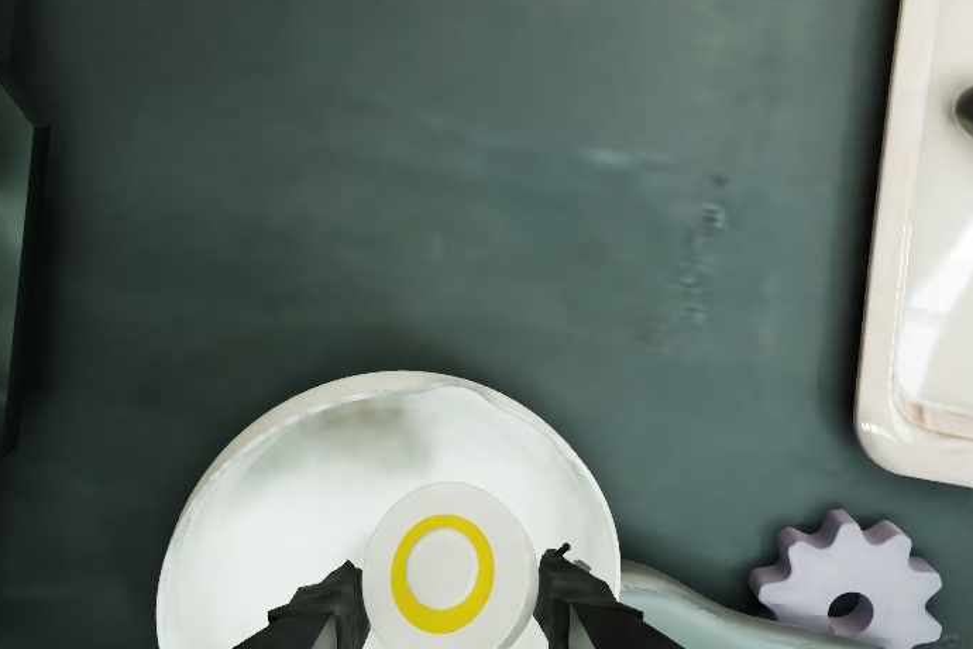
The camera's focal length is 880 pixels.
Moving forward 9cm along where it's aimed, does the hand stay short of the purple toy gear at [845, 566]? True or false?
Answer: false
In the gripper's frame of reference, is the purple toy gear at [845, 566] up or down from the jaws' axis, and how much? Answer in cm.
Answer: It's 2.0cm down in the gripper's frame.
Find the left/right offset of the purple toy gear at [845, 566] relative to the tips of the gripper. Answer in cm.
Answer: Roughly 11.0cm right.
